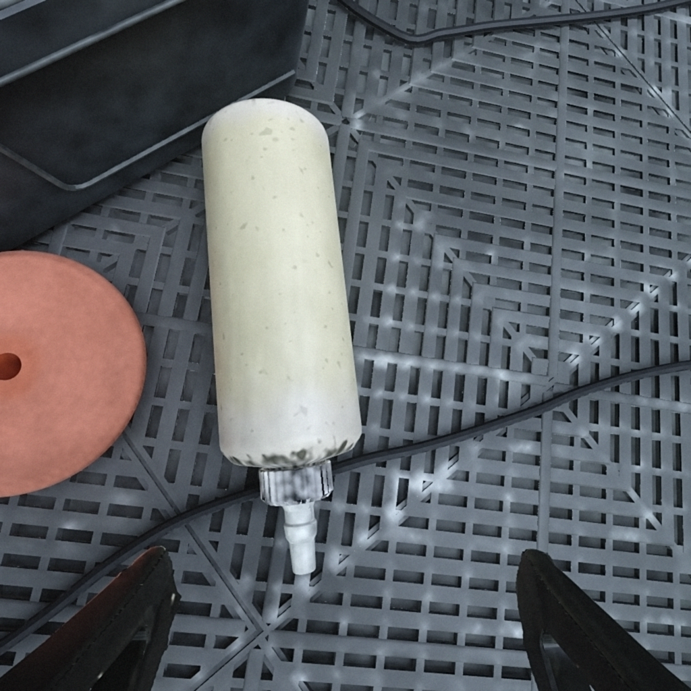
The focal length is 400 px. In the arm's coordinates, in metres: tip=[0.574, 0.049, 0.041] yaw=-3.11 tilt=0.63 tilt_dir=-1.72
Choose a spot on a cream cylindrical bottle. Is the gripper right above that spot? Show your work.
Cream cylindrical bottle: at (285, 308)
Going straight down, the gripper lands at: (317, 484)
Offset right in the picture ≈ -0.017 m
Offset up in the picture ≈ 0.076 m
Picture right, in the arm's axes = (cos(yaw), sin(yaw)) = (cos(-3.11), sin(-3.11)) = (-1.000, -0.032)
Picture up, in the arm's axes = (-sin(yaw), cos(yaw)) = (0.032, -1.000)
Move = offset right × picture right + offset up × picture up = -0.017 × (-1.000, -0.032) + 0.076 × (0.032, -1.000) = (0.019, -0.075) m
Goal = tip + move = (0.574, 0.049) + (0.019, -0.075) = (0.593, -0.026) m
Distance to move = √(0.019² + (-0.075)²) = 0.077 m
Lined up (within 0.02 m)? 0.077 ≥ 0.02, so no
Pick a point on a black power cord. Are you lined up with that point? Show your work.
Black power cord: at (434, 445)
Going straight down, the gripper lands at: (317, 484)
Offset right in the picture ≈ 0.061 m
Offset up in the picture ≈ 0.020 m
Picture right, in the arm's axes = (cos(yaw), sin(yaw)) = (cos(-3.11), sin(-3.11)) = (-1.000, -0.032)
Picture up, in the arm's axes = (-sin(yaw), cos(yaw)) = (0.032, -1.000)
Move = offset right × picture right + offset up × picture up = 0.061 × (-1.000, -0.032) + 0.020 × (0.032, -1.000) = (-0.060, -0.022) m
Goal = tip + move = (0.574, 0.049) + (-0.060, -0.022) = (0.514, 0.027) m
Distance to move = √((-0.060)² + (-0.022)²) = 0.064 m
Lined up (within 0.02 m)? 0.064 ≥ 0.02, so no
